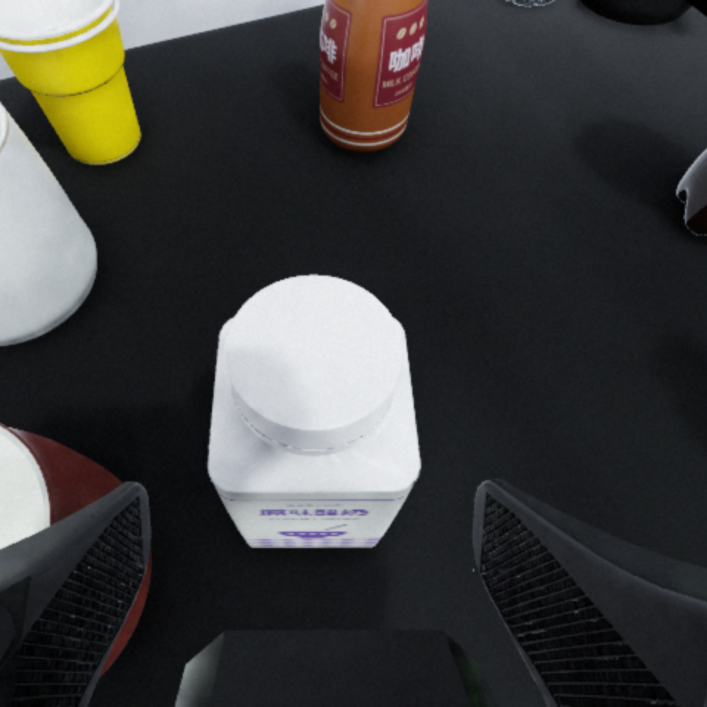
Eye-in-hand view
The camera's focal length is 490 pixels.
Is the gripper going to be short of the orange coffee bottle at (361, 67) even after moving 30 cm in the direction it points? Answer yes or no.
no
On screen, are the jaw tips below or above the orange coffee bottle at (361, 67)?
below
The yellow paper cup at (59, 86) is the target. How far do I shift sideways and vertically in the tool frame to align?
left by 13.3 cm and up by 15.4 cm
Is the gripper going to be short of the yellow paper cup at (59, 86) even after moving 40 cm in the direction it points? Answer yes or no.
no
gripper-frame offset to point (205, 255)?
left by 5.7 cm, up by 6.3 cm and forward by 17.4 cm
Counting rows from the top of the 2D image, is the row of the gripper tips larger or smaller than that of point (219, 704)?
smaller
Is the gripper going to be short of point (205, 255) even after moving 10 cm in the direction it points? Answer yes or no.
yes
